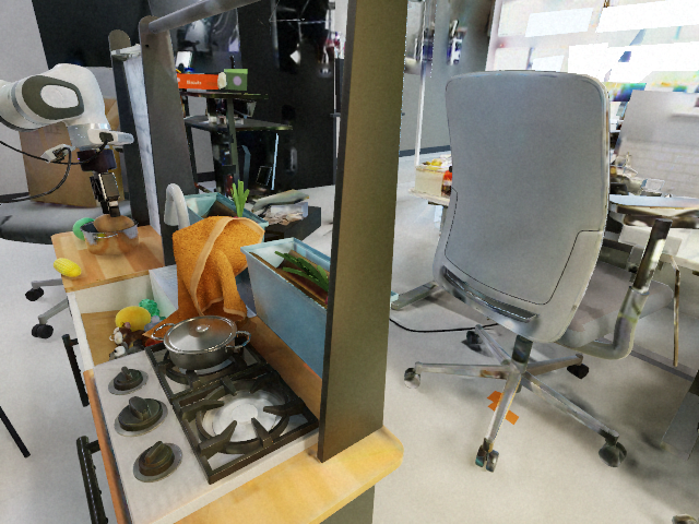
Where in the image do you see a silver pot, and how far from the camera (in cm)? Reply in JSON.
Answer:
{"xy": [199, 359], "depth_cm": 54.6}

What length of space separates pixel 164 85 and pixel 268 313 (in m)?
0.555

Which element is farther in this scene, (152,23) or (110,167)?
(110,167)

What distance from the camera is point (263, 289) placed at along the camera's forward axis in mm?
609

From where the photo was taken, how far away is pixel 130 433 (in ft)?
1.553

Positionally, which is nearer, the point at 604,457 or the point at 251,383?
the point at 251,383

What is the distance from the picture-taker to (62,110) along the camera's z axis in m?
0.857

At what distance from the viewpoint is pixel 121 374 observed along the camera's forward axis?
551mm

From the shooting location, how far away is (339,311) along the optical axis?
39.6cm

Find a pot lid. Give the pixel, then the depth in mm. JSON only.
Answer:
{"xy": [201, 336], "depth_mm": 564}

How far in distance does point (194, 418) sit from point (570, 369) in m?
1.450

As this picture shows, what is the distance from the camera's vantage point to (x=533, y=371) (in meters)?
1.356

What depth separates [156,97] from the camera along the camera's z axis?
829mm

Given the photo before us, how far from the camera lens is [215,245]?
2.299 feet

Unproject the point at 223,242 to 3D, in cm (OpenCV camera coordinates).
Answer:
(-22.1, -3.4, 70.3)

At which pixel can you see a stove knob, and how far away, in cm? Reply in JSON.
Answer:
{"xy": [137, 419], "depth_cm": 48.2}

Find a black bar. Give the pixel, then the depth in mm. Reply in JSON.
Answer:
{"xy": [84, 452], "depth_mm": 537}

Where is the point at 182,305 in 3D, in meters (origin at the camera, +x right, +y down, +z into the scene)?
(-0.282, 0.073, 0.679)

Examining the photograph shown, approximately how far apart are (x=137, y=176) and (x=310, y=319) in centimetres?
92.3

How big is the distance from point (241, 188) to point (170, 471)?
1.593 ft

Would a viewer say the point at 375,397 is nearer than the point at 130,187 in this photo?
Yes
